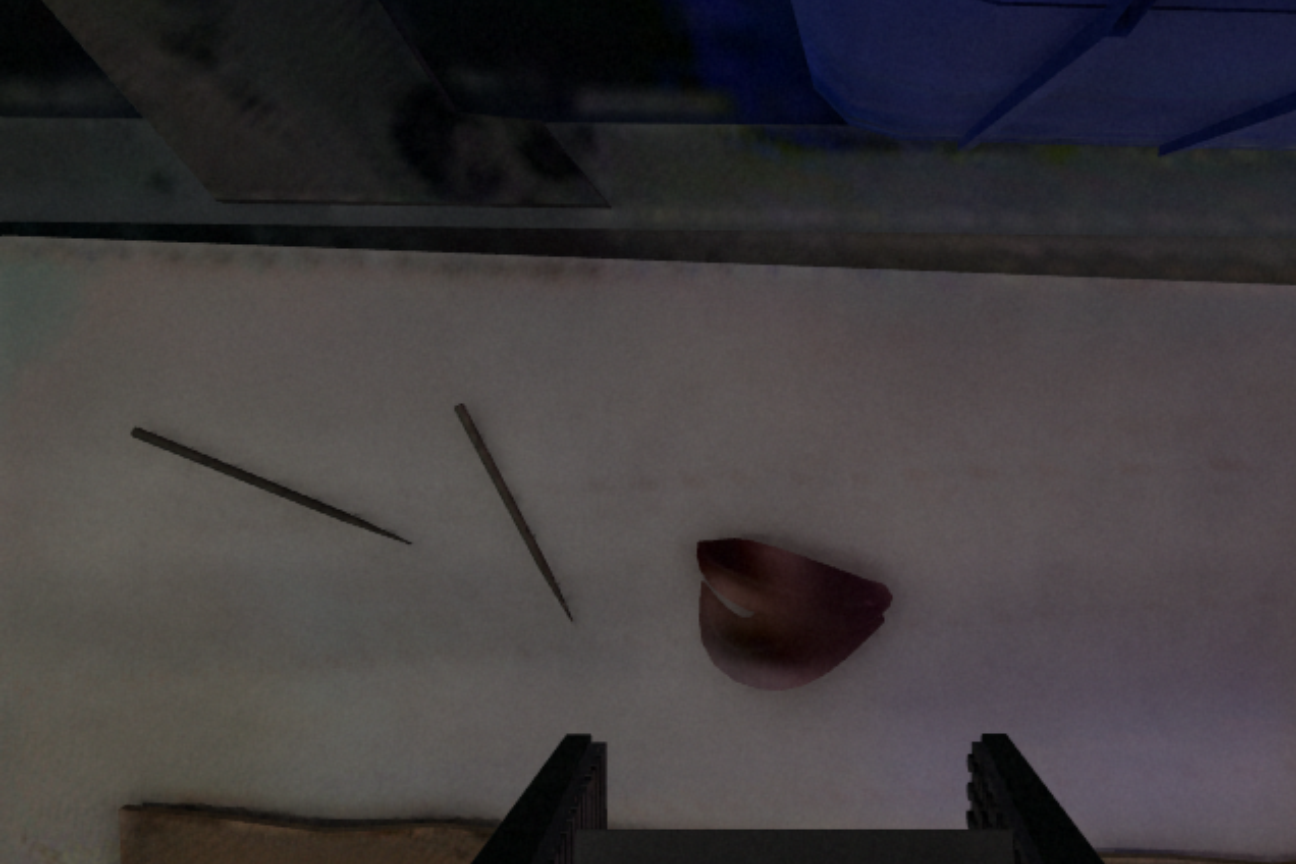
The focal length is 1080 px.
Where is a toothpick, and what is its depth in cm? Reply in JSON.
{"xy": [182, 453], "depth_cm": 27.3}
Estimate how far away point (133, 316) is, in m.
0.28
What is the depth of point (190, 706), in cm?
27.6
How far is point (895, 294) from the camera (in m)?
0.28
